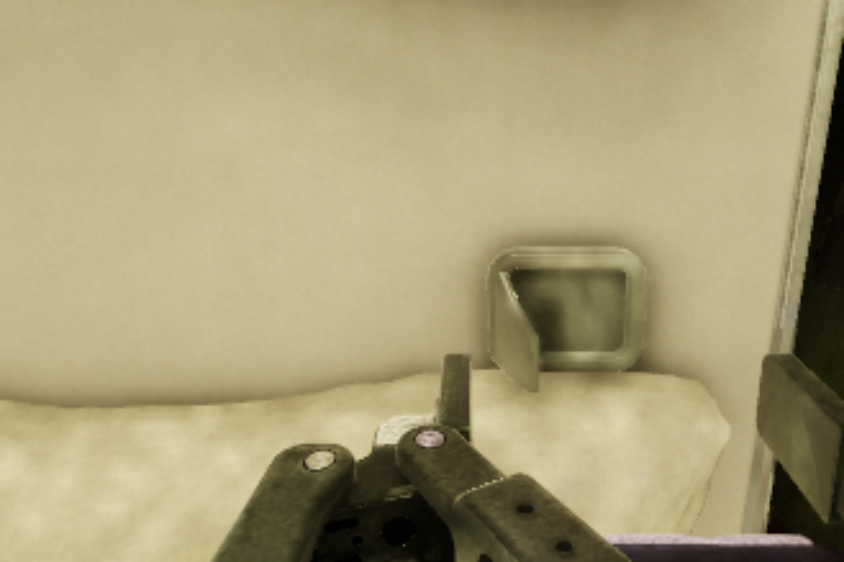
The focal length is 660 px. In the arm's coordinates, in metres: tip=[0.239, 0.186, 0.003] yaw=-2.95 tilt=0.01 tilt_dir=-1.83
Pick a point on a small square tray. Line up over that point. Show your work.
Small square tray: pixel (575, 306)
Where the gripper would land: (584, 308)
Offset right in the image ≈ -0.002 m
Offset up in the image ≈ 0.000 m
Image right, in the arm's axes = (cos(yaw), sin(yaw)) = (cos(-2.95), sin(-2.95)) = (-0.982, -0.190)
Image up, in the arm's axes = (-sin(yaw), cos(yaw)) = (0.190, -0.982)
Move = offset right × image right + offset up × image up = -0.002 × (-0.982, -0.190) + 0.000 × (0.190, -0.982) = (0.002, 0.000) m
Goal = tip + move = (0.239, 0.186) + (0.002, 0.000) = (0.241, 0.186) m
Distance to move = √(0.002² + 0.000²) = 0.002 m
Lined up before the move (within 0.02 m)? 0.002 < 0.02, so yes
